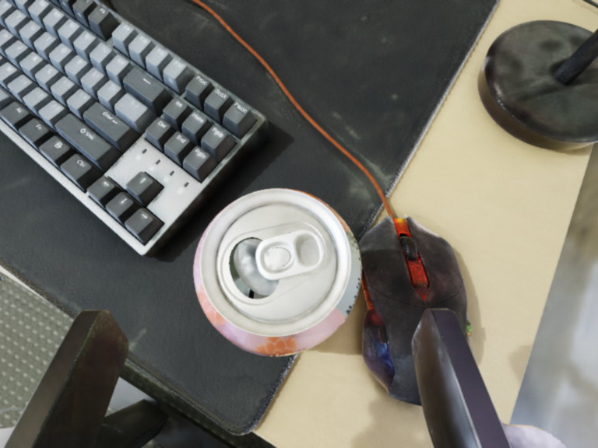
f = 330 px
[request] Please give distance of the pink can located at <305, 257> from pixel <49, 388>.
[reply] about 3.1 in
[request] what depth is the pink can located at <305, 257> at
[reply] about 4.7 in
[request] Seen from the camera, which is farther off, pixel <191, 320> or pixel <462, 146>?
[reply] pixel <462, 146>
